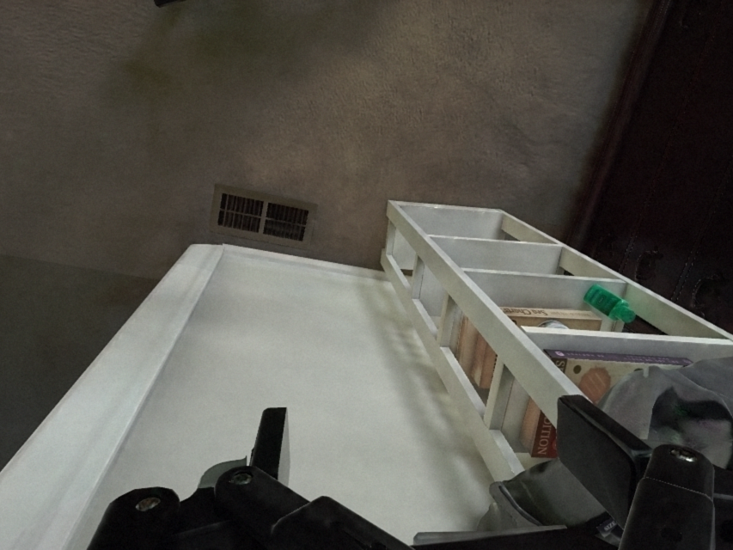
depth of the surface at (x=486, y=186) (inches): 56
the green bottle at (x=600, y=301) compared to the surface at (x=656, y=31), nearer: green bottle at (x=600, y=301)
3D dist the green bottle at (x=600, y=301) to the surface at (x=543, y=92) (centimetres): 76
